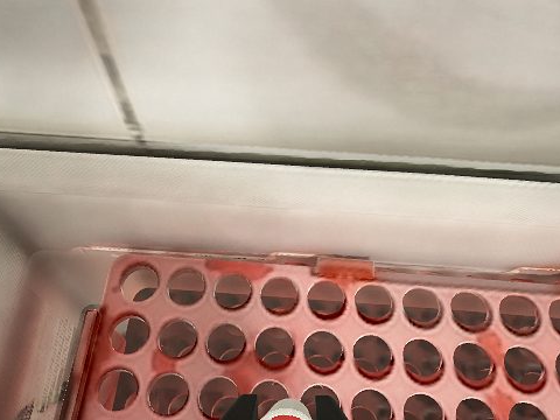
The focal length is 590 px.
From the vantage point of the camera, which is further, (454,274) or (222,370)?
(454,274)

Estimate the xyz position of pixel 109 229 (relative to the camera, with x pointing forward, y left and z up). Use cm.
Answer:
(20.7, 5.9, -0.7)

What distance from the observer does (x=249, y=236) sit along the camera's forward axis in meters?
0.20

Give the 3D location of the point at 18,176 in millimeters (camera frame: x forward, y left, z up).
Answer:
(190, 83, 11)

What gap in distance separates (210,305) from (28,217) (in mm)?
69

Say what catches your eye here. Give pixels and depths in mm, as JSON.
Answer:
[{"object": "red tube rack", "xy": [398, 334], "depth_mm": 195}]

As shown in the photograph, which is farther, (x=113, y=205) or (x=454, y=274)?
(x=454, y=274)

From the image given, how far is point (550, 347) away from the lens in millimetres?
191

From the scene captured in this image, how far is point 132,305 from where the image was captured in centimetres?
20.1

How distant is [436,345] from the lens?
194 millimetres

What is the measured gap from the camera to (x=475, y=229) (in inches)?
7.26

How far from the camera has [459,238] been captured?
0.626 ft

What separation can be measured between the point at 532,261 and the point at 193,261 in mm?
116

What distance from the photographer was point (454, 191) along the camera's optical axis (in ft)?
0.60

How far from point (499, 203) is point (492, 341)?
1.80 inches

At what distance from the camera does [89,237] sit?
8.42 inches

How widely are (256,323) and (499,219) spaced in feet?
0.28
